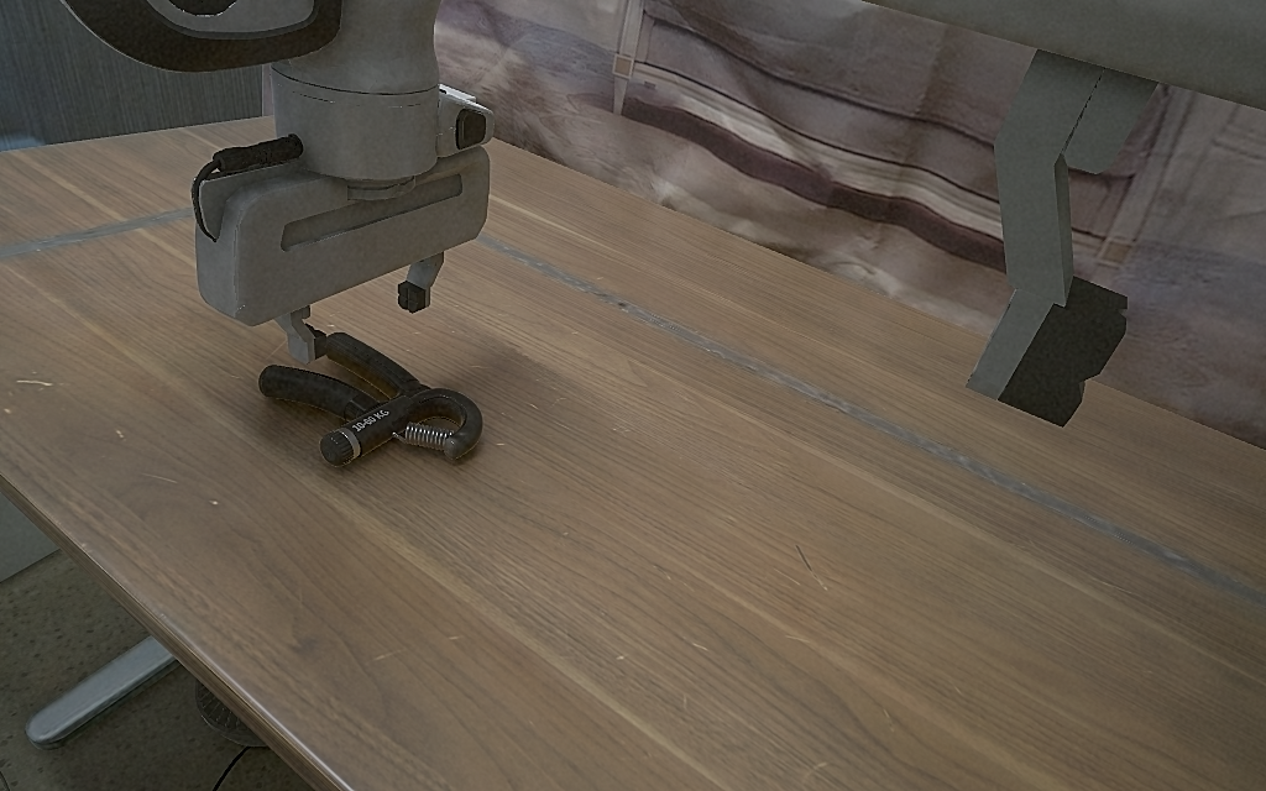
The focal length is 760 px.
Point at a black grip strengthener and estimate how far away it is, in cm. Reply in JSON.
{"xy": [382, 422], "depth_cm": 49.9}
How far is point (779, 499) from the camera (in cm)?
53.8
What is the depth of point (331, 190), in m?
0.414
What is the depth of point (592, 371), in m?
0.631
